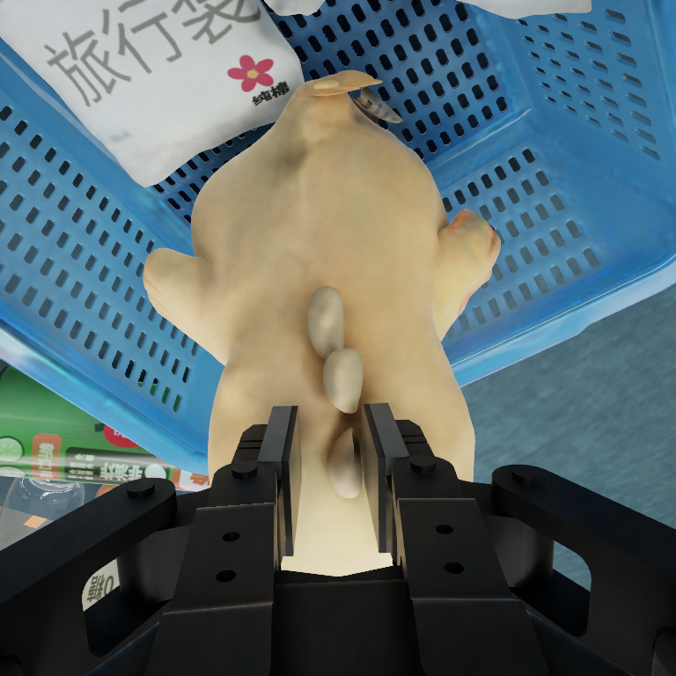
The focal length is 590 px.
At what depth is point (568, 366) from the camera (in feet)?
1.398

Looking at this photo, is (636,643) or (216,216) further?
(216,216)

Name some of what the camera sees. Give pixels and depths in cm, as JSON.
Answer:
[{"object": "blue basket", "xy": [588, 174], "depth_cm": 25.8}]

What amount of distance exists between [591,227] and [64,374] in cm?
22.6

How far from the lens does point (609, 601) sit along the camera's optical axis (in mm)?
89

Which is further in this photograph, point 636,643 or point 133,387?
point 133,387

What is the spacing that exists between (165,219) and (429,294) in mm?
163

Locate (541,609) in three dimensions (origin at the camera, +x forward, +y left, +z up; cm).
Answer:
(10.3, -3.6, -4.7)

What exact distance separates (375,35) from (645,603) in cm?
24.9

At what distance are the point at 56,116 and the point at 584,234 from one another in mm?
240

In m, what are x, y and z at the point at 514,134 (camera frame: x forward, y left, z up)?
(0.291, -0.087, 0.101)

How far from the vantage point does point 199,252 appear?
0.804 feet

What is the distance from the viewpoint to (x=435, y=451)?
0.554 ft

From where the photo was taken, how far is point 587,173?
0.258 metres

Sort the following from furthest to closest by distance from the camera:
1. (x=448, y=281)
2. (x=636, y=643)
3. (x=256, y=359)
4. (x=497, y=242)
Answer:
(x=497, y=242) → (x=448, y=281) → (x=256, y=359) → (x=636, y=643)

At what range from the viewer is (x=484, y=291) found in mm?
264

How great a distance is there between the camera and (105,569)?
0.406m

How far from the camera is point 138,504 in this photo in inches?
4.05
